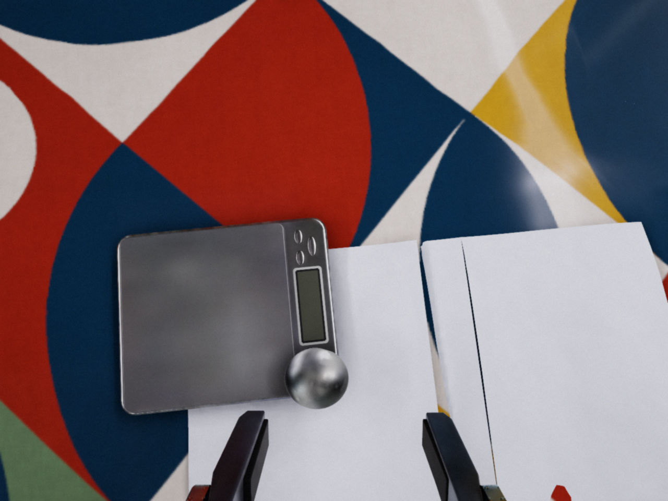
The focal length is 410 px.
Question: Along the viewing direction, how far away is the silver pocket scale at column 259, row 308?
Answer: 0.241 meters

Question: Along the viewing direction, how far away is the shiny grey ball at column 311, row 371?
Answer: 0.211 meters

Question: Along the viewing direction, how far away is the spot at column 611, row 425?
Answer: 0.248 meters

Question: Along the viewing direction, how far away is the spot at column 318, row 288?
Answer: 0.247 meters

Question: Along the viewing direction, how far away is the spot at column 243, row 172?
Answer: 0.273 meters

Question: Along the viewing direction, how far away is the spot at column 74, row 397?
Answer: 0.250 meters

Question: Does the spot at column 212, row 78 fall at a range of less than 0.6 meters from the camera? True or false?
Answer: True

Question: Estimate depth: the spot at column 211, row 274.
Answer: 0.244 meters

